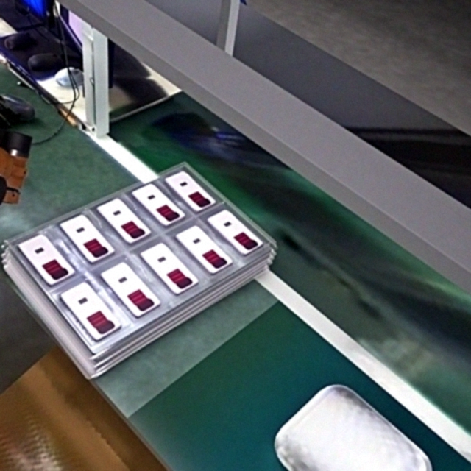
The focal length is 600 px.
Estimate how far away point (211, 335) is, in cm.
131.7
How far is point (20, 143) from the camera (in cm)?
117.2
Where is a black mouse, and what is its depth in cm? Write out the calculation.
Pixel: (34, 62)
Edge pixels: (28, 62), (62, 62)
Span in the image = 62 - 28 = 34 px
Actual span ≈ 10.0 cm
Distance = focal length · actual span / span in the image = 600 · 10.0 / 34 = 176.5 cm
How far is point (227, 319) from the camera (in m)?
1.353
